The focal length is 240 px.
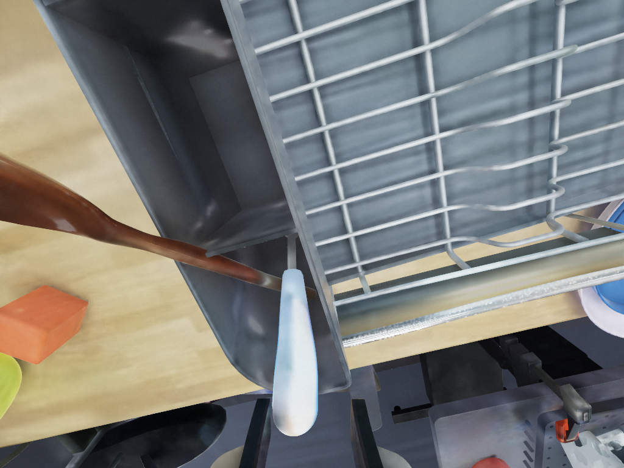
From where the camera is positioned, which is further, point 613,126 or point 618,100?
point 618,100

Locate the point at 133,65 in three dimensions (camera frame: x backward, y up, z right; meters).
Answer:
(-0.110, 0.077, -0.082)

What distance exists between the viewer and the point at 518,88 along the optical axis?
7.74 inches

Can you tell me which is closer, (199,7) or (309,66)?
(199,7)

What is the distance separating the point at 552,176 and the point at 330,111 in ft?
0.632

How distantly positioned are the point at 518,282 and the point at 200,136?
0.814 feet

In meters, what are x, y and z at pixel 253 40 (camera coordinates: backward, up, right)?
(-0.171, 0.138, -0.042)

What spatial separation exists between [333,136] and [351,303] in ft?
0.468

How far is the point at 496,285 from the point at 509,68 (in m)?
0.145

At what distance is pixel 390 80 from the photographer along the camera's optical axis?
7.35 inches

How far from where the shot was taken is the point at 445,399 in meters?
1.240

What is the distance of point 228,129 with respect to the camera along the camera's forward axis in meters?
0.171

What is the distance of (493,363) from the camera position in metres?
1.163

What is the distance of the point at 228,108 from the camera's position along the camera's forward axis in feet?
0.545

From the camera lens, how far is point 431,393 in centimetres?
122.8

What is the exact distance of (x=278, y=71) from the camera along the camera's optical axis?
178 millimetres

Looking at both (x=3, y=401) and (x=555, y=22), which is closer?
(x=555, y=22)

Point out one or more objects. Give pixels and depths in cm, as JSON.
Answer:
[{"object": "orange cube", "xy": [24, 338], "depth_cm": 24.3}]
